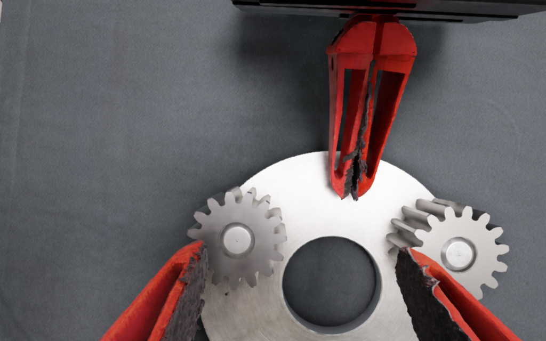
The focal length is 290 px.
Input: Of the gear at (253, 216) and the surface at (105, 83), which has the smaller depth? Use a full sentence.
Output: Of the two, the gear at (253, 216) and the surface at (105, 83), the one nearest the camera is the gear at (253, 216).
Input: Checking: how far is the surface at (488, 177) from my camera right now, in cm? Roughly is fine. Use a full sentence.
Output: From where the picture was taken, the surface at (488, 177) is about 15 centimetres away.
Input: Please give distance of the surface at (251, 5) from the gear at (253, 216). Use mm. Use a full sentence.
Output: The distance of the surface at (251, 5) from the gear at (253, 216) is about 83 millimetres.
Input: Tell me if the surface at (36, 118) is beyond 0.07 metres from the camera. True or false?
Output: true
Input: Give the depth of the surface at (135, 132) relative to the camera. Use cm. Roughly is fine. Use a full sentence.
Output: Looking through the camera, the surface at (135, 132) is about 16 centimetres away.
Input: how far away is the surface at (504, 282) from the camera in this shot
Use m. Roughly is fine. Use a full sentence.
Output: Along the camera's viewing axis, the surface at (504, 282) is 0.16 metres out.
